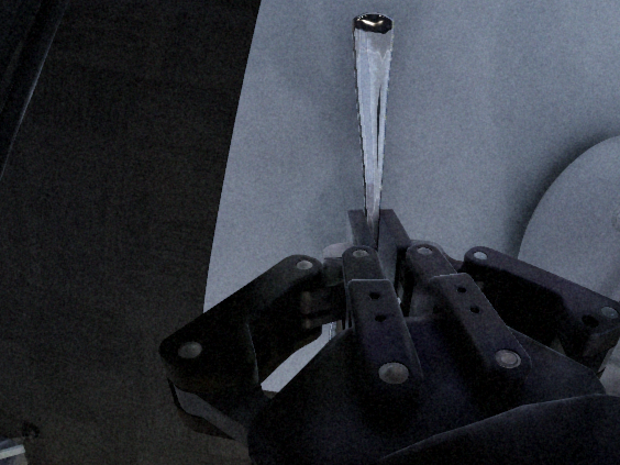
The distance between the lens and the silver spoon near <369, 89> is 6 in.
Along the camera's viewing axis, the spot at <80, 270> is 36 in out.
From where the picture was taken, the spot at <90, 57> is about 27 in away.
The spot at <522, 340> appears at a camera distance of 3 in.
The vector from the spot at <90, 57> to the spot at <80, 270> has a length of 21 in.
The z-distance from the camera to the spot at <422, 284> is 4 in.
